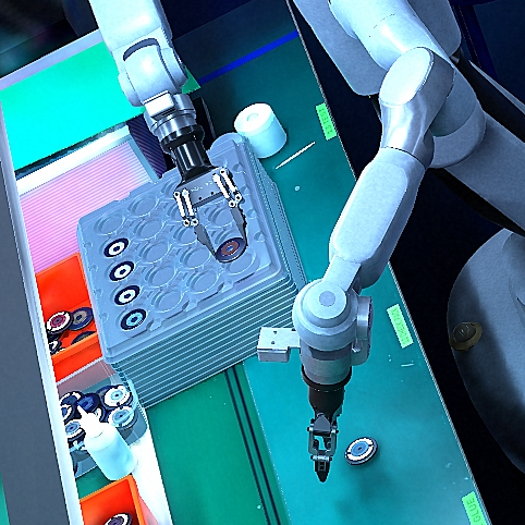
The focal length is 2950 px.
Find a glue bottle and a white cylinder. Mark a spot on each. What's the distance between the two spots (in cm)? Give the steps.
Glue bottle: at (107, 459), depth: about 432.9 cm
White cylinder: at (253, 130), depth: about 474.9 cm
Gap in the image plane: about 53.3 cm
Depth gap = 474.9 - 432.9 = 42.0 cm
Straight-line distance = sqrt(gap in the image plane^2 + depth gap^2) = sqrt(53.3^2 + 42.0^2) = 67.9 cm
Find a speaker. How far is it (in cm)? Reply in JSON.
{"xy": [124, 397], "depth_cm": 443.4}
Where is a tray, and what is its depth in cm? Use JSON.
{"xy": [174, 293], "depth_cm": 443.8}
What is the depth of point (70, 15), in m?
4.938
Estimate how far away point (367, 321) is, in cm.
390.9
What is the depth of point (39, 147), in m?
4.686
